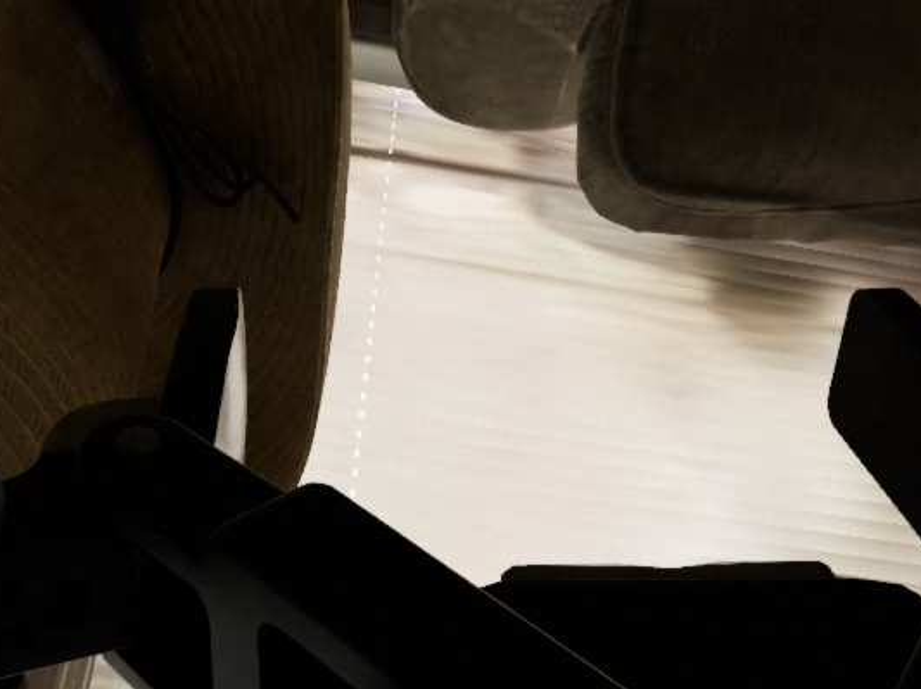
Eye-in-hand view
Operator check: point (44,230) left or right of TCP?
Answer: Left
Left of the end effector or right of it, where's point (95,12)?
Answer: Left
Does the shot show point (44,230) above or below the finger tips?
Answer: Above
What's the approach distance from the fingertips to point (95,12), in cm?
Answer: 12.0cm
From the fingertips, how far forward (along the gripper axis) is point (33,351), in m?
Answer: 0.053m
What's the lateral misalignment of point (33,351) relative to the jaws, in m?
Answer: 0.091m to the left
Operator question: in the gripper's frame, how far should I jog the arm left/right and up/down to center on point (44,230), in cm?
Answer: 8.9cm to the left, 1.1cm down
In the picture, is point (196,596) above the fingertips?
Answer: No
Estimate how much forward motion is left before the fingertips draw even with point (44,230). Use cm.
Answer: 6.6cm
